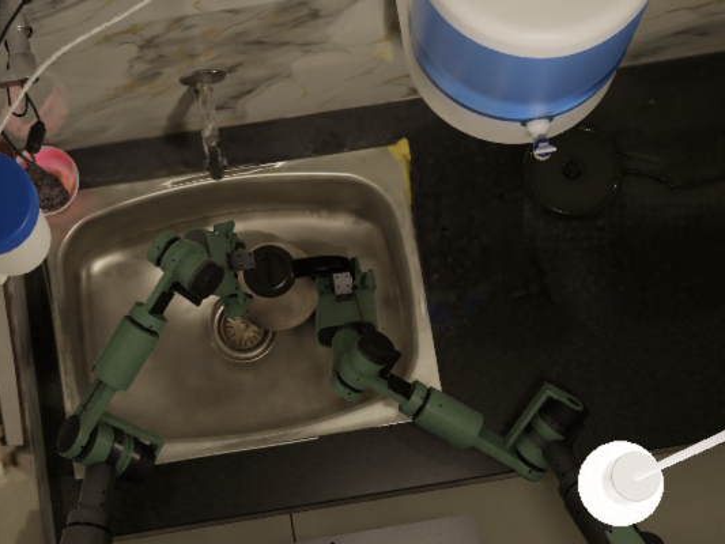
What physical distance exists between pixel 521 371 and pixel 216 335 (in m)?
0.550

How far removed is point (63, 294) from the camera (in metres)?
3.290

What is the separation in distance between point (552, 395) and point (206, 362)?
0.700 meters

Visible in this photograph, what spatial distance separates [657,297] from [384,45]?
65.3cm

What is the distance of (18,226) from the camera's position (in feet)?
7.014

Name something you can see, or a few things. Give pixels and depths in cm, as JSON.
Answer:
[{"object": "long grey bar", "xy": [0, 316], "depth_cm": 308.5}]

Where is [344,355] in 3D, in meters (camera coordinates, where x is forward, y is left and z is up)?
(3.050, 0.027, -0.127)

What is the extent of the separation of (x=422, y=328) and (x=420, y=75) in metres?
0.738

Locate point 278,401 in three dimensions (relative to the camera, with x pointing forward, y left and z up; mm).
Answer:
(3452, 145, -223)

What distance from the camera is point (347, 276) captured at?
3.238m

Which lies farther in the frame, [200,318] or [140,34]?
[200,318]

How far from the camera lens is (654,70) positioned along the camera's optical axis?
11.090ft

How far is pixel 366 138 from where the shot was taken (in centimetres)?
334.6

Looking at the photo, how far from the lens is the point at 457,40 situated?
2.345 metres

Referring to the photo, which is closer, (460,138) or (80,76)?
(80,76)

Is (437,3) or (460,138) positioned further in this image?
(460,138)

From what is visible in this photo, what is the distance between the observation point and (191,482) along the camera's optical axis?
3238 mm

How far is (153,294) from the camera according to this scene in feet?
9.478
